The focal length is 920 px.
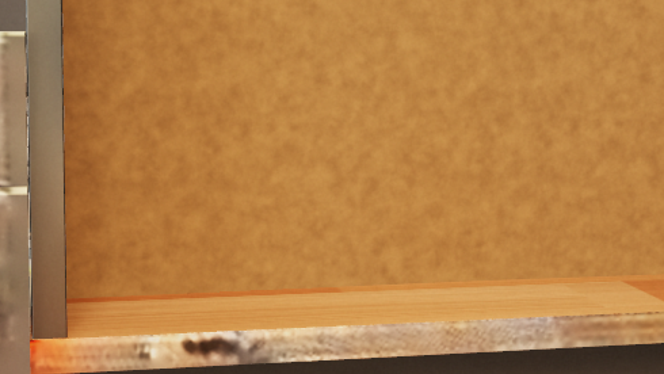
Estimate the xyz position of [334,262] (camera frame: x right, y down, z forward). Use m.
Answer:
(0.000, 0.028, 0.348)

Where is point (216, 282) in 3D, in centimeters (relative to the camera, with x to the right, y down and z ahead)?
(-4.2, 3.5, 33.5)

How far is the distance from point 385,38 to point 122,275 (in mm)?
128

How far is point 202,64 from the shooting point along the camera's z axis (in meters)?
0.318

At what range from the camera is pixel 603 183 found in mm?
375

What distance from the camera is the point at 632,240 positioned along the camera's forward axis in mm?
383

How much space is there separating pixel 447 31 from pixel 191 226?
0.387 ft

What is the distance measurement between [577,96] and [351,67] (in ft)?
0.296

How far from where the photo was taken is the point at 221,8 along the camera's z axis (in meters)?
0.317

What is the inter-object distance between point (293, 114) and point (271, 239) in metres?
0.046

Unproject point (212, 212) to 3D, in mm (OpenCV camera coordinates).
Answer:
(-43, 9, 329)

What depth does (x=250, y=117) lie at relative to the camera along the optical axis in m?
0.327

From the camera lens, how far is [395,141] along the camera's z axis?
0.346 m

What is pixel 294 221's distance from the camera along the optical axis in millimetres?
340

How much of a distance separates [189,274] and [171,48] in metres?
0.082

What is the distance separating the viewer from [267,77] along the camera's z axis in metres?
0.327

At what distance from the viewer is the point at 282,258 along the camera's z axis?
0.341m
